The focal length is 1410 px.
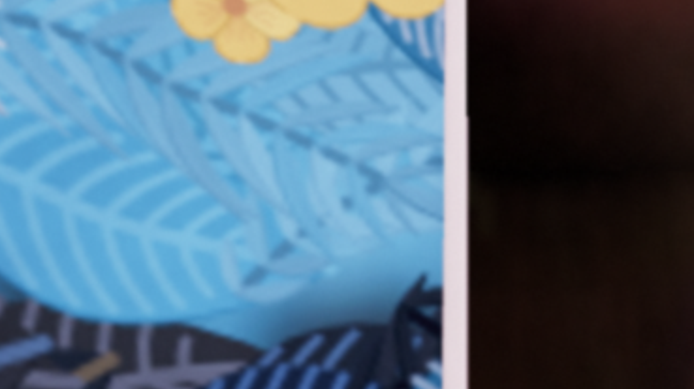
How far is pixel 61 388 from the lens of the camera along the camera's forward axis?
23.7cm

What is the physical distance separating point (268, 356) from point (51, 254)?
0.134 feet

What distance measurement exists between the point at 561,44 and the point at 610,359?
0.165 ft

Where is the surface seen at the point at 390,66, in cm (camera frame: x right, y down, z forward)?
(0.9, -2.5, 28.1)

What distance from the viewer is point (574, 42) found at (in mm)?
194

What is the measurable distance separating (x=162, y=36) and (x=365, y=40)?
0.133ft

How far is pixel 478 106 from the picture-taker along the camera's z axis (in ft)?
0.691

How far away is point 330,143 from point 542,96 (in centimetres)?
7.1

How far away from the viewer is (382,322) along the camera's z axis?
25.7 cm

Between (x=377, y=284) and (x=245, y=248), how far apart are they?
0.082ft

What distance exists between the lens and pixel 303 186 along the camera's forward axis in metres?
0.266

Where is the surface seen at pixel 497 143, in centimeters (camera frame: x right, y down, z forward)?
(2.4, -0.8, 22.0)

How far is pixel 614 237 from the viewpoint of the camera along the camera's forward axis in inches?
8.72

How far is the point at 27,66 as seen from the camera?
0.250 m

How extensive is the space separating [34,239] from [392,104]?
0.075 metres

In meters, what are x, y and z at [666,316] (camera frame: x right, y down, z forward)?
(0.049, 0.019, 0.215)

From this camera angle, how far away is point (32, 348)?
237 millimetres

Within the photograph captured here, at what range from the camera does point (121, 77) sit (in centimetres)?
26.1
